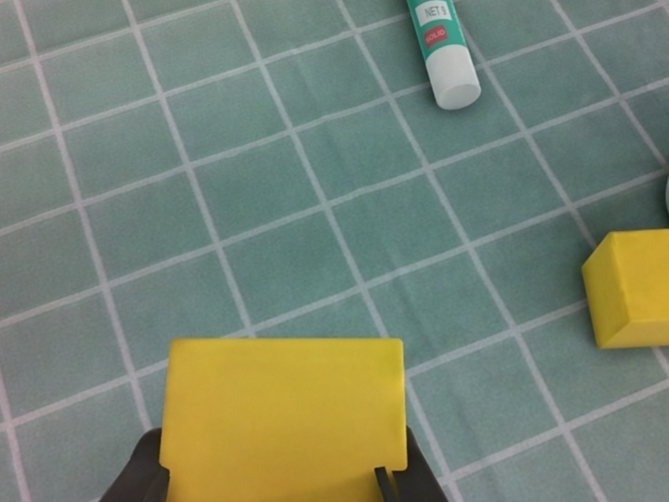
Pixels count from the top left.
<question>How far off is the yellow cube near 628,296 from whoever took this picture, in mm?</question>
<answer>I'd estimate 259 mm.</answer>
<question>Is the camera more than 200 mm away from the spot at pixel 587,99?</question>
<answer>yes</answer>
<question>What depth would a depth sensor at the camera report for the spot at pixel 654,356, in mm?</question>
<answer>I'd say 286 mm.</answer>
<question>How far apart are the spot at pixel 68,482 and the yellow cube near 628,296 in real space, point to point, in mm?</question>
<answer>Best guess: 209 mm.</answer>
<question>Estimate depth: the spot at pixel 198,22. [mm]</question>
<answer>Roughly 350 mm from the viewpoint.</answer>
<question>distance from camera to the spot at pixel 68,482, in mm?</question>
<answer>Estimated at 269 mm.</answer>
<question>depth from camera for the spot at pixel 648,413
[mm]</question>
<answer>I'd estimate 278 mm.</answer>
